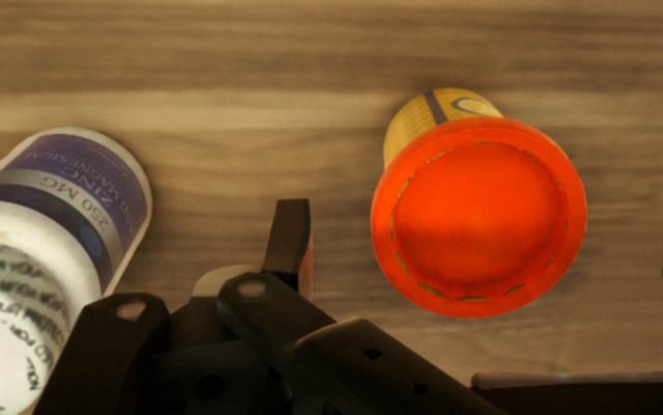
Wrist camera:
Q1. Suppose you drive the end effector forward by 3 inches. Would you still come up short of point (627, 172)? Yes or no?
A1. No.

Q2. how much do we translate the arm in the plane perpendicular to the gripper's axis to target point (86, 141)
No need to be exact. Answer in a sentence.
A2. Shift 4 inches left and 0 inches up.

Q3. How far does the TCP still need to travel forward to reach the level of point (337, 92)? No need to be exact. Tell me briefly.
A3. Something like 2 inches.

Q4. Looking at the image, is point (337, 92) situated on the gripper's left or right? Tell me briefly.
A4. Should be left.

Q5. Exercise: find the lateral displacement from the fingertips to point (627, 172). No need to be exact. Tell me briefly.
A5. Roughly 2 inches right.

